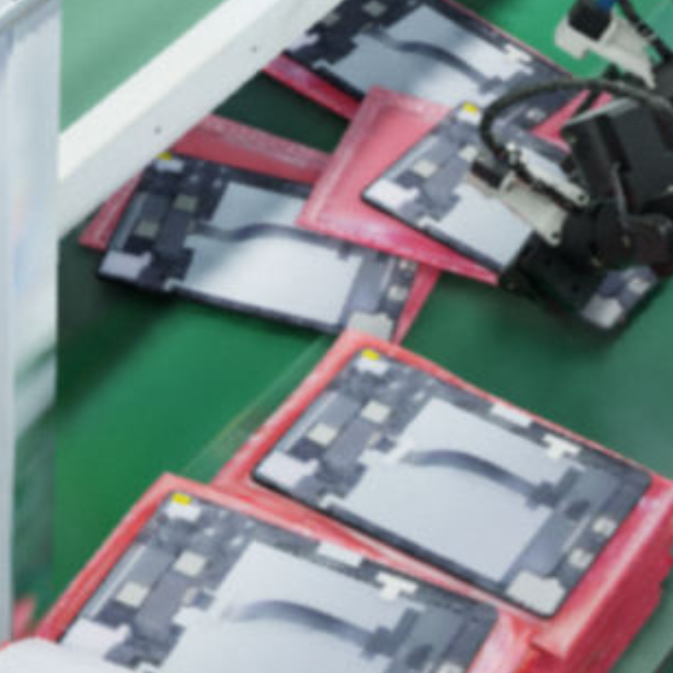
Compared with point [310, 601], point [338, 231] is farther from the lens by 0.44 meters.
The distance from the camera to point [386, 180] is 2.25 meters.
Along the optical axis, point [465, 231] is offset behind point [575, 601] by 0.36 meters.
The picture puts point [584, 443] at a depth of 1.97 meters.
